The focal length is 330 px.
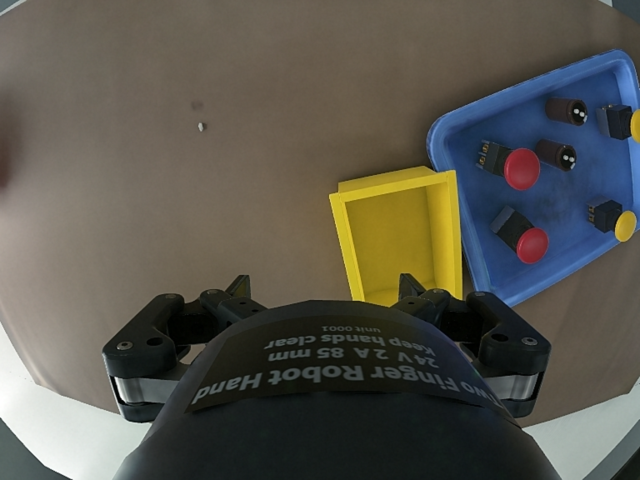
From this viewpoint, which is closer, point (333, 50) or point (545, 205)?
point (333, 50)

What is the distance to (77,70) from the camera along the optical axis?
0.285 m

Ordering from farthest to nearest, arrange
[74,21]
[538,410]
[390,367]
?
[538,410], [74,21], [390,367]

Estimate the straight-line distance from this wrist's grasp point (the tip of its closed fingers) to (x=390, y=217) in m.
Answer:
0.183

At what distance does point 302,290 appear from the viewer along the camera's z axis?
0.399 metres

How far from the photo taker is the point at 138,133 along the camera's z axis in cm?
32.1

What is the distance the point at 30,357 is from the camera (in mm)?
509

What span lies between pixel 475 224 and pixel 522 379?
0.305 metres

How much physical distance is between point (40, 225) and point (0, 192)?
0.375ft

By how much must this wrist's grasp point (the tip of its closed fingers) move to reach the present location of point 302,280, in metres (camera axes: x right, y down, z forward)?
(-0.023, 0.022, 0.198)

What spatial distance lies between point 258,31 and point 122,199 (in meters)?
0.256

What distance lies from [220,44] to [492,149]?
0.297 metres

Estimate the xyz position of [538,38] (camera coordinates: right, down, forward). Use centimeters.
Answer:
(24.9, -22.9, 26.2)

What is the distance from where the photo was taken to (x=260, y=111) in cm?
31.3

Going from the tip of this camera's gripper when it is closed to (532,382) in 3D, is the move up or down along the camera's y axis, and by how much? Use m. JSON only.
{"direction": "down", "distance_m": 0.018}

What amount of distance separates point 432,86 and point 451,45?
5.2 centimetres

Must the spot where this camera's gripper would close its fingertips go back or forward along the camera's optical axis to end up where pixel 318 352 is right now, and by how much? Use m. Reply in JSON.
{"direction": "back", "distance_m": 0.155}

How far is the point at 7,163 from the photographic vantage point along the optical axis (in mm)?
330

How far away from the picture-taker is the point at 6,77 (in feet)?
0.903

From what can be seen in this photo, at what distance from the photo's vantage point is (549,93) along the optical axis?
284 mm

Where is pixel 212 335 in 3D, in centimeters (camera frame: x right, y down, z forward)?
(-4.7, 4.1, 13.2)

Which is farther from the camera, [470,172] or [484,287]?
[484,287]

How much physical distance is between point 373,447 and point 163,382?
0.266 ft

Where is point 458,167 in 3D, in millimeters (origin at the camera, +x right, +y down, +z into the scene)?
(151, -79, 328)

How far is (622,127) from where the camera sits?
0.248 meters

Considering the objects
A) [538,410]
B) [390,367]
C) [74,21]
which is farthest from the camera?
[538,410]

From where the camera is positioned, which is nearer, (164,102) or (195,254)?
(164,102)
